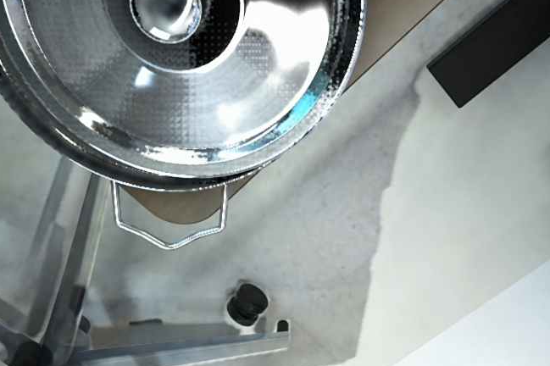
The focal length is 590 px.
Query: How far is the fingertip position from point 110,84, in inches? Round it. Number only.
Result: 4
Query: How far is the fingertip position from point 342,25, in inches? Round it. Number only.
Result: 4
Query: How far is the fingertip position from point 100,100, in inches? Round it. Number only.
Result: 4
